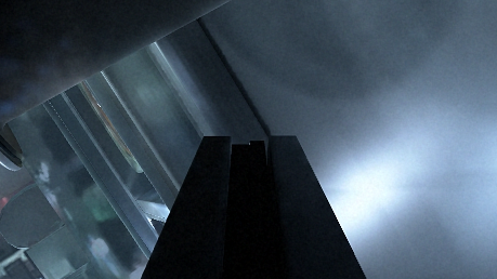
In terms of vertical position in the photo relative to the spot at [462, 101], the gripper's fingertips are further down.
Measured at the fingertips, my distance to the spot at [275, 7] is 314 millimetres.
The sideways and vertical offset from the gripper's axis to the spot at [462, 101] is 115 millimetres right and 34 millimetres down.
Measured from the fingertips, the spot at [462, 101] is 224 millimetres away.
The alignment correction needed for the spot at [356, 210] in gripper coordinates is 98 millimetres right and 173 millimetres down.
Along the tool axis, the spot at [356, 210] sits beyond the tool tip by 328 millimetres.
